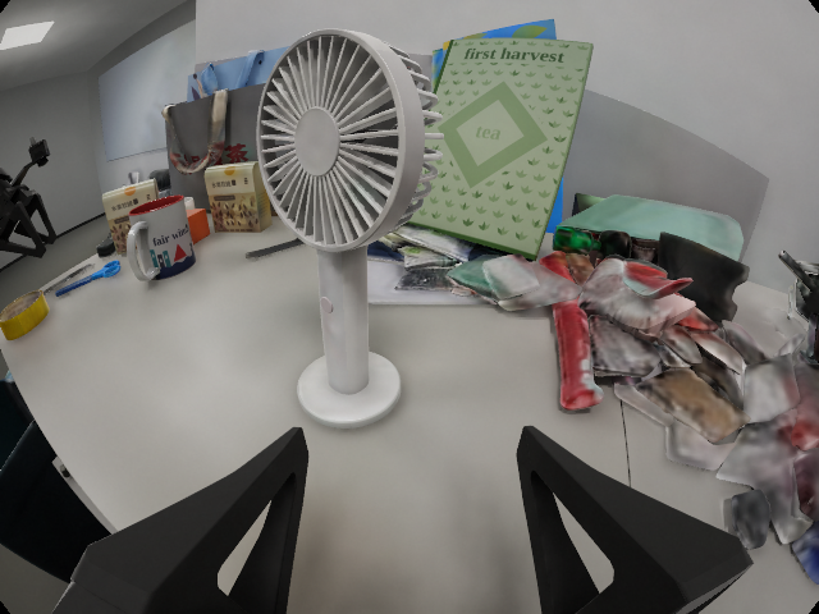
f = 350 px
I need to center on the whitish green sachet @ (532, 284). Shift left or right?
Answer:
I'd say right.
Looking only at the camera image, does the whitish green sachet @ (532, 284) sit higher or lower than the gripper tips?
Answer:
The whitish green sachet @ (532, 284) is higher in the camera image.
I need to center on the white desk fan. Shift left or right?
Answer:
I'd say left.
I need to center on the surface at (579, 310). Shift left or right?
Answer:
I'd say right.
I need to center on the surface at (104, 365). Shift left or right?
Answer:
I'd say left.
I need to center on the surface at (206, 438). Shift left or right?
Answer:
I'd say left.
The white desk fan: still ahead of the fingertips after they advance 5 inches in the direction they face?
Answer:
No.
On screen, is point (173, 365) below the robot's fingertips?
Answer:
No.
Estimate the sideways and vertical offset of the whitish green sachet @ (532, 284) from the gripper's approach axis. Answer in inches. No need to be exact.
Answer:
Move 5 inches right and 1 inch down.
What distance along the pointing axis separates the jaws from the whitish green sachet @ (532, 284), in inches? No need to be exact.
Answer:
About 8 inches along the axis.
